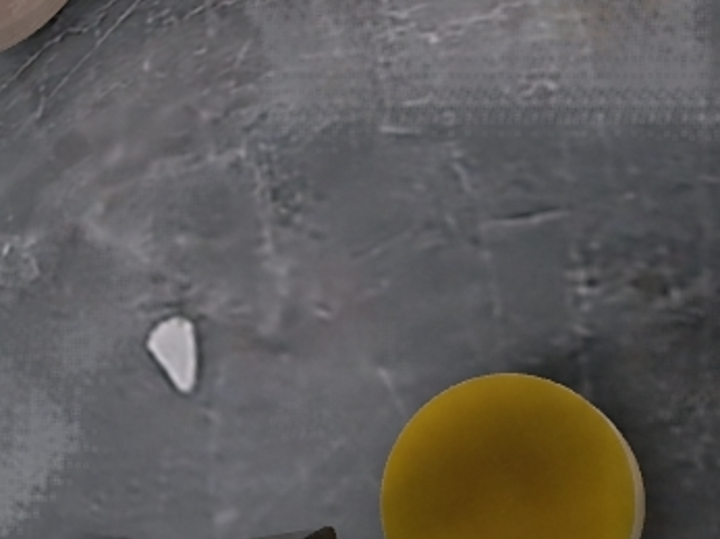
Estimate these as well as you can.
The surface at x=366, y=322 closer than 2 inches to the lens?
A: No
B: Yes
A
Is it the case that the surface at x=142, y=258 is closer to the camera than the surface at x=592, y=270?
A: No
B: Yes
A
the depth at the surface at x=258, y=479?
A: 4.6 inches
B: 7.4 inches
A
Compute the depth of the surface at x=326, y=1 in camera coordinates.
A: 1.0 inches
B: 3.1 inches
C: 1.7 inches
D: 5.5 inches
D
Find out if the surface at x=314, y=195 is farther than 10 inches from the camera
A: No
B: Yes
A
distance camera the surface at x=638, y=83
A: 1.1 inches
B: 4.4 inches
C: 2.2 inches
D: 0.5 inches
B
how far apart the surface at x=366, y=322 and the surface at x=326, y=1
A: 2.3 inches
B: 0.2 inches
C: 0.5 inches
D: 1.1 inches
A
From the surface at x=258, y=479, how far is the surface at x=638, y=83?
A: 0.8 inches
B: 1.6 inches
C: 3.1 inches
D: 6.0 inches
C
